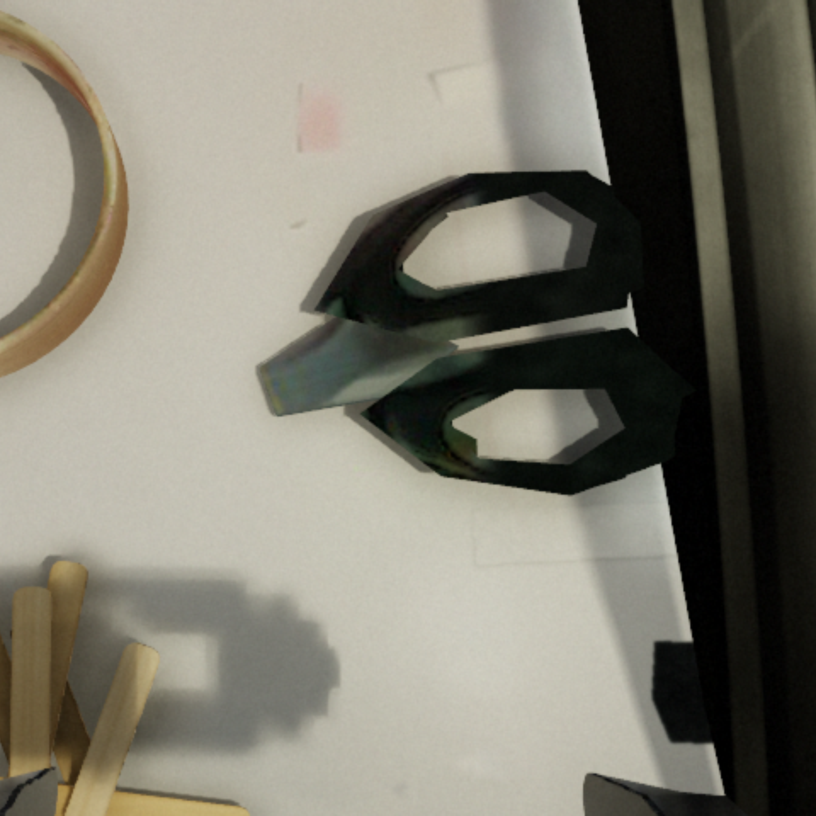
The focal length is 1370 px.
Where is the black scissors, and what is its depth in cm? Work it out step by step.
Location: (398, 371)
Edges: (416, 195), (513, 487)
Apparent size = √((513 − 416)² + (487 − 195)²) = 308 px
Real size ≈ 7.4 cm
Depth = focal length × real size / apparent size = 1370 × 7.4 / 308 = 32.9 cm
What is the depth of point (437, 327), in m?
0.33
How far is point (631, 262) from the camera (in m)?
0.33
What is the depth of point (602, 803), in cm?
21.8
